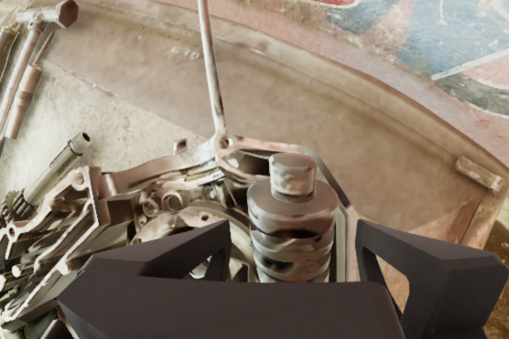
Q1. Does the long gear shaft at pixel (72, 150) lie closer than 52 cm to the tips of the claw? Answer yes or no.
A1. yes

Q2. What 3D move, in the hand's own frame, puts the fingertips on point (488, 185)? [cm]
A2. Move 19.1 cm right, 2.1 cm down and 11.4 cm forward.

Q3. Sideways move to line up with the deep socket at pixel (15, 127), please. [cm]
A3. Estimate: 30.8 cm left.

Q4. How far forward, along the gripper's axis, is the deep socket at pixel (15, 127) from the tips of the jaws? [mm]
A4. About 123 mm along the axis.

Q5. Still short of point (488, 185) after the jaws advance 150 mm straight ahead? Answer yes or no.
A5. no

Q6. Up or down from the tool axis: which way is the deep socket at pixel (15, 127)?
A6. You'd move up.

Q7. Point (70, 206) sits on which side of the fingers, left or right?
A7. Left, as far as I can tell.

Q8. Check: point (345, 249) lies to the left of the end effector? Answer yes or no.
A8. no

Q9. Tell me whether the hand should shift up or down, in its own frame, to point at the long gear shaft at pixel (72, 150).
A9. It's up.

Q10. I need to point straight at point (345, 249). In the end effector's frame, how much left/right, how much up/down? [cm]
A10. Aligning the claw with point (345, 249) in the tool frame takes 2.8 cm right and 2.1 cm down.

